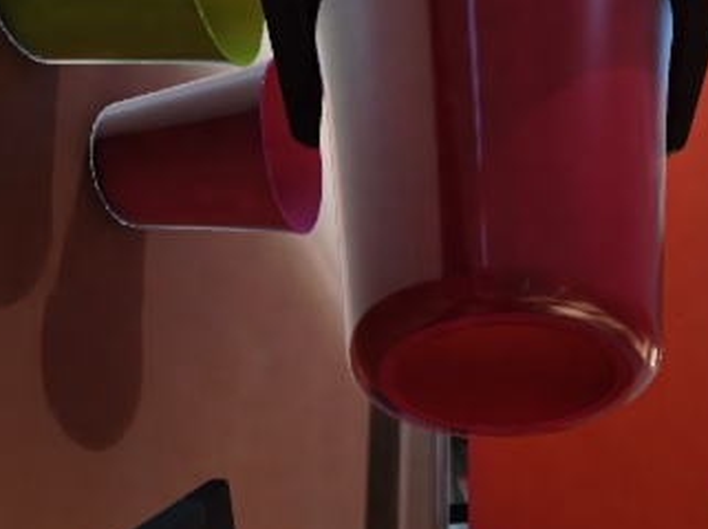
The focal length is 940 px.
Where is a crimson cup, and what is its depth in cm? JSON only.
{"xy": [508, 1], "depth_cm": 16.3}
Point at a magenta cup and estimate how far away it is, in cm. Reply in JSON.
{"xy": [201, 131], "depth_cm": 37.8}
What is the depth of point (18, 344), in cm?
33.9
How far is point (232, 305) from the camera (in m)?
0.533
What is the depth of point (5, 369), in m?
0.331
